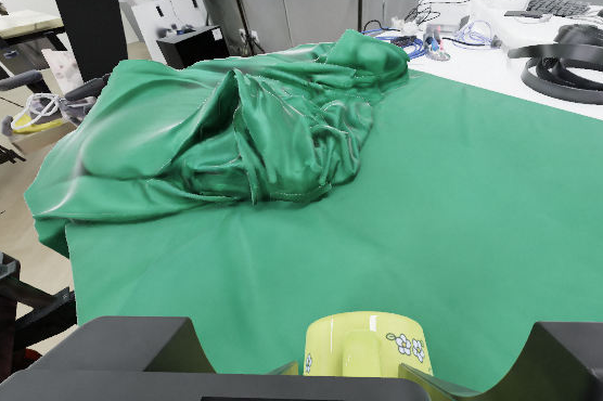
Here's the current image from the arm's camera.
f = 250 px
> How far off is pixel (131,253) from the hand's fingertips? Reply in plain English.
From the end effector fingertips to pixel (131,253) it is 30.2 centimetres.
> how far to strafe and how far to raise or lower to aim at pixel (350,215)
Reply in plain English.
To center pixel (350,215) on the tool axis, the gripper moves 1.0 centimetres right and 1.2 centimetres up.
> How far are you from pixel (340,306)? Measure from the fingertips. Reply in plain English.
The straight-line distance between the gripper tips and pixel (340,306) is 11.0 centimetres.
